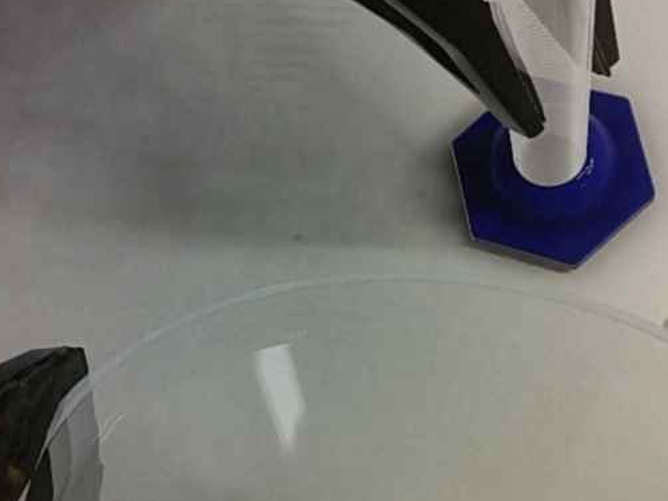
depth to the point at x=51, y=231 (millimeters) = 308
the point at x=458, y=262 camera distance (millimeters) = 272
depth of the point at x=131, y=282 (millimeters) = 296
